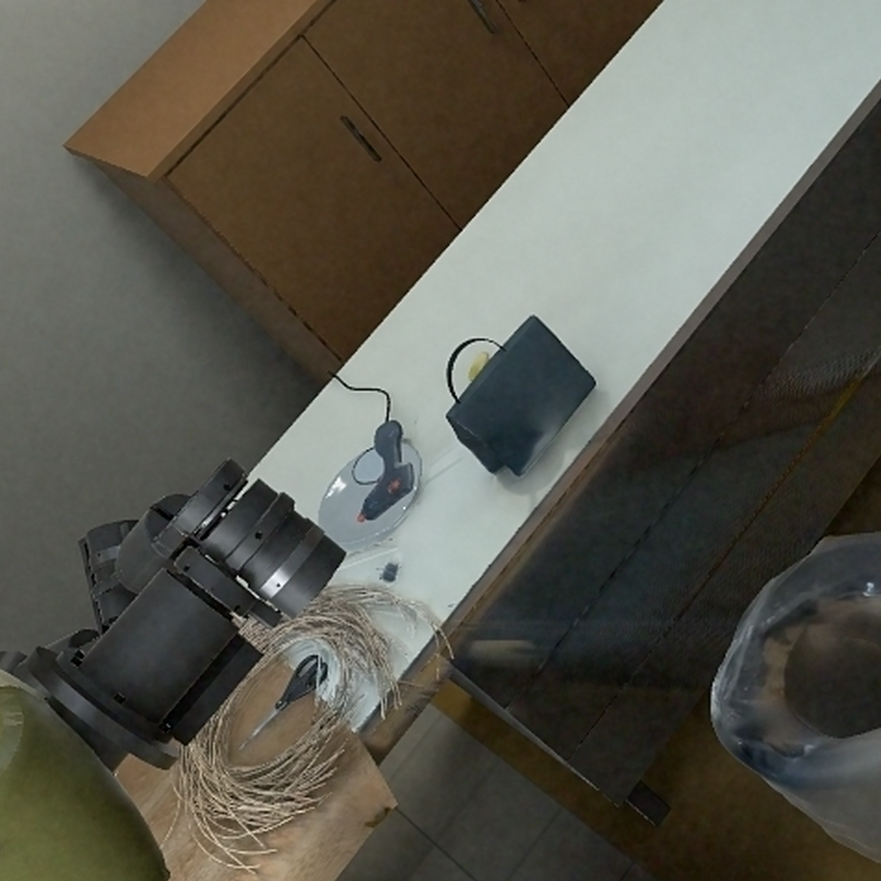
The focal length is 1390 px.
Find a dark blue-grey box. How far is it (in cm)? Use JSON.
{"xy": [533, 408], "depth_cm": 198.1}
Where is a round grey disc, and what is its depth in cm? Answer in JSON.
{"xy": [347, 496], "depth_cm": 217.4}
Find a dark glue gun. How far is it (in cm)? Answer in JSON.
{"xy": [376, 504], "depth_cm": 208.6}
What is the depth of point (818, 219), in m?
2.149
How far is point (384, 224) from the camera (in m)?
2.997
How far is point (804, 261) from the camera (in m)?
2.155
